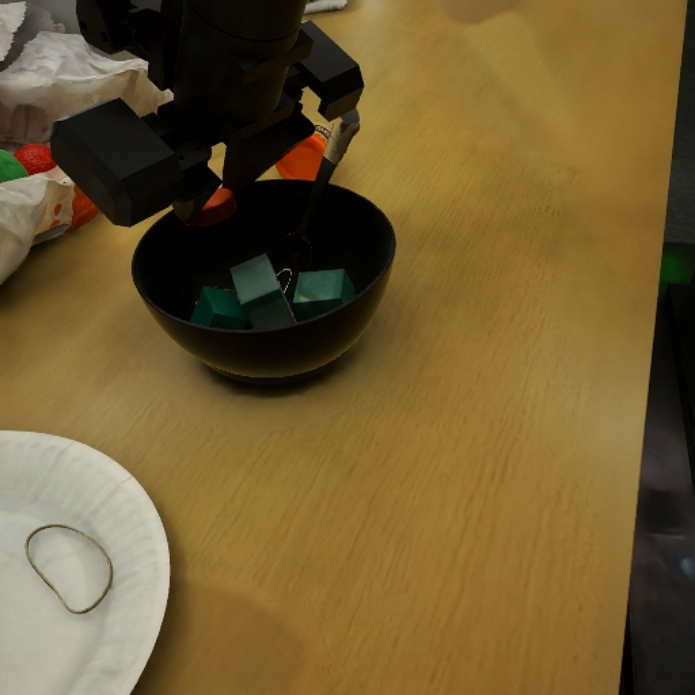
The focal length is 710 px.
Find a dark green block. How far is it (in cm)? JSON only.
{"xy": [269, 293], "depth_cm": 45.1}
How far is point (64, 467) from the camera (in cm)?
40.1
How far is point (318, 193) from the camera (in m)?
0.513
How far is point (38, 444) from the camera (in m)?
0.412
